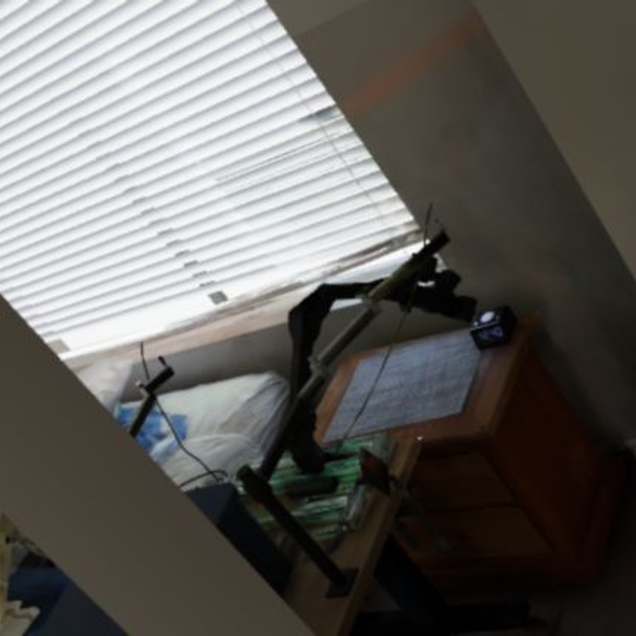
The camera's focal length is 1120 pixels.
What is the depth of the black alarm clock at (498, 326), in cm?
288.0
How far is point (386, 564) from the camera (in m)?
2.851
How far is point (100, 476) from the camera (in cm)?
119.2
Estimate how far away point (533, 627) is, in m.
2.868
